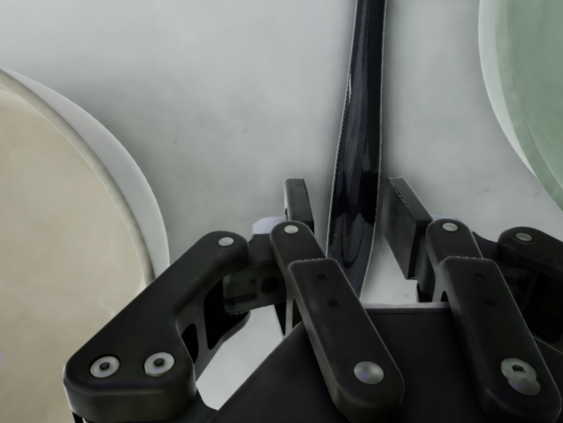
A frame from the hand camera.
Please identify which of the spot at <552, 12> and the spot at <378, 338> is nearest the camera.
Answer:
The spot at <378, 338>
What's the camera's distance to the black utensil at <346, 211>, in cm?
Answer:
Approx. 17.1 cm
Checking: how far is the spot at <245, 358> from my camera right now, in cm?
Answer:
Approx. 21.0 cm
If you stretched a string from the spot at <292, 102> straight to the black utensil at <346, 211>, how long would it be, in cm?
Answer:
Approx. 4.9 cm
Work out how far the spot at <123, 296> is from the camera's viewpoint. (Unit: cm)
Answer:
Approx. 19.3 cm
